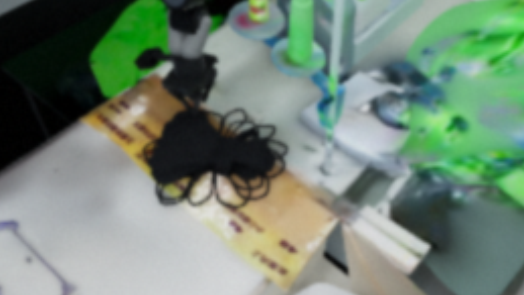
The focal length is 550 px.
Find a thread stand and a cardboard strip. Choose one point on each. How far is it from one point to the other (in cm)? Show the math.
Thread stand: at (282, 59), depth ~ 100.2 cm
Cardboard strip: at (278, 227), depth ~ 98.0 cm
Gap across the image ~ 29.9 cm
Depth gap = 100.2 - 98.0 = 2.2 cm
Distance = sqrt(gap across the image**2 + depth gap**2) = sqrt(29.9**2 + 2.2**2) = 30.0 cm
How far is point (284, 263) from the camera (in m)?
0.932
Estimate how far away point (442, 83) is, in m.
1.230
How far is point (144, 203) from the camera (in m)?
1.006
